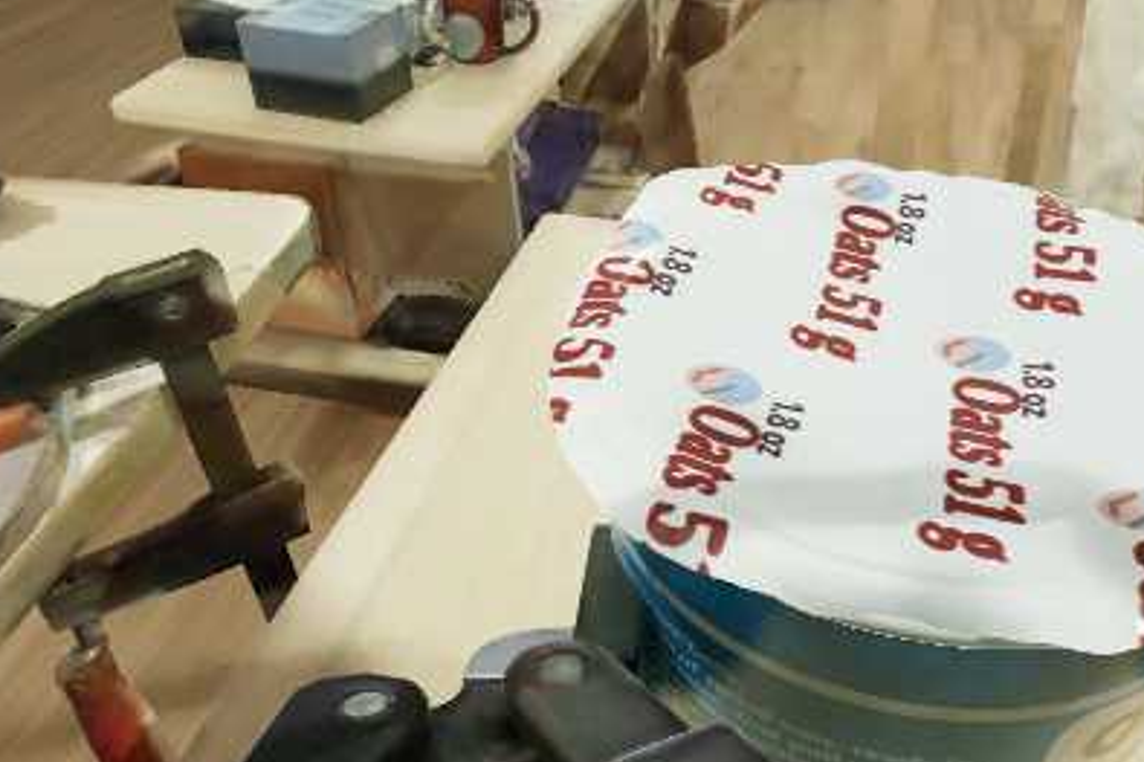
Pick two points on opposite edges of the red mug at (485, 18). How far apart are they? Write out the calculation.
Physical span ≈ 12.3 cm
Endpoints: (446, 24), (538, 11)
Span in the image = √((538 − 446)² + (24 − 11)²) = 93 px
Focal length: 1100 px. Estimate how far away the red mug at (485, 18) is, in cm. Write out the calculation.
Depth = focal length × physical span ÷ span in the image = 1100 × 12.3 ÷ 93 = 145.5 cm
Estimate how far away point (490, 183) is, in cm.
145.6
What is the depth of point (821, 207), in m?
0.17
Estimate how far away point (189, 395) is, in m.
0.39
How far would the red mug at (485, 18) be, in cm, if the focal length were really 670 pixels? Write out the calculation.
Depth = focal length × physical span ÷ span in the image = 670 × 12.3 ÷ 93 = 88.6 cm
